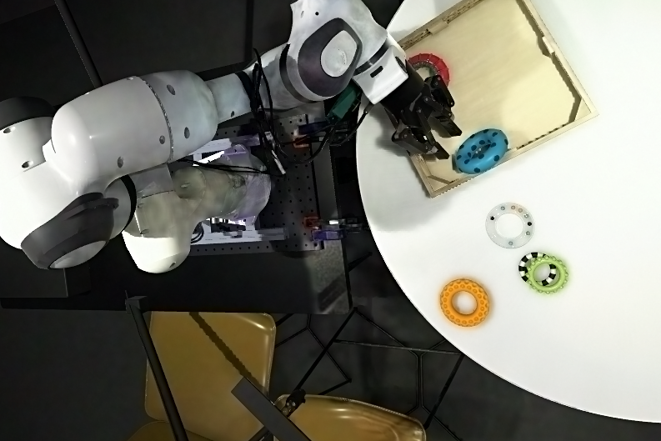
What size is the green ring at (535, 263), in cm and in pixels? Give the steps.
Actual span: about 6.2 cm
Edges: (528, 278), (565, 270)
Span in the image = sqrt((565 - 528)^2 + (278 - 270)^2) = 38 px
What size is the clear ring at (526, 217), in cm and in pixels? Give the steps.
Actual span: about 8.4 cm
Edges: (510, 201), (510, 249)
Span in the image = 249 - 201 = 48 px
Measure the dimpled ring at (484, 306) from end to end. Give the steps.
Actual span: about 8.7 cm
Edges: (446, 285), (482, 320)
Span in the image = sqrt((482 - 446)^2 + (320 - 285)^2) = 50 px
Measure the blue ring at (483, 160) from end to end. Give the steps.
Actual span: about 9.5 cm
Edges: (456, 164), (507, 138)
Span in the image = sqrt((507 - 456)^2 + (164 - 138)^2) = 57 px
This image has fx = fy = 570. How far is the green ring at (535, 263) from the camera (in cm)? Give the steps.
Depth = focal length * actual span / span in the image = 570 * 6.2 / 38 = 93.0 cm
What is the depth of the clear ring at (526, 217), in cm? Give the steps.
Depth = focal length * actual span / span in the image = 570 * 8.4 / 48 = 99.8 cm
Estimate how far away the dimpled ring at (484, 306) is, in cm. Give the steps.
Depth = focal length * actual span / span in the image = 570 * 8.7 / 50 = 99.2 cm
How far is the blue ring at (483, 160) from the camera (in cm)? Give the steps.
Depth = focal length * actual span / span in the image = 570 * 9.5 / 57 = 95.0 cm
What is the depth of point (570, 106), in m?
0.974
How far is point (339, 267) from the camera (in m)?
1.271
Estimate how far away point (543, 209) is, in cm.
100.3
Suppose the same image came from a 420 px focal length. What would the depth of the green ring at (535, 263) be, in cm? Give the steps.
Depth = focal length * actual span / span in the image = 420 * 6.2 / 38 = 68.5 cm
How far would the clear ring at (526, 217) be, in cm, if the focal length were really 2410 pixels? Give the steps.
Depth = focal length * actual span / span in the image = 2410 * 8.4 / 48 = 421.8 cm
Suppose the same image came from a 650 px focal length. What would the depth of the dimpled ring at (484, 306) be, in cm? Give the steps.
Depth = focal length * actual span / span in the image = 650 * 8.7 / 50 = 113.1 cm
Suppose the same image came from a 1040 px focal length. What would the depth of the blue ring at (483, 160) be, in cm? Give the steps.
Depth = focal length * actual span / span in the image = 1040 * 9.5 / 57 = 173.3 cm
